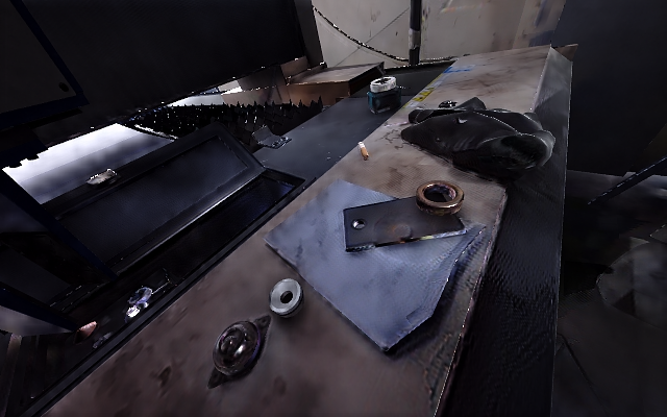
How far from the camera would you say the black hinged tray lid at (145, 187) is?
31.4 cm
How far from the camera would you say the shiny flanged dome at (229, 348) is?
12.5 cm
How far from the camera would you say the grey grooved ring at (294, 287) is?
15.0 cm
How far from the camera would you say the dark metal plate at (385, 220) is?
18.6 cm
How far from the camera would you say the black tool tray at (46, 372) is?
20.5 cm
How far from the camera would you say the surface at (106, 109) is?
47.5 cm
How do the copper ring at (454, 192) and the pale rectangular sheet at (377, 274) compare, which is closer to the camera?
The pale rectangular sheet
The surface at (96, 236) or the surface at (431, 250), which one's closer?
The surface at (431, 250)
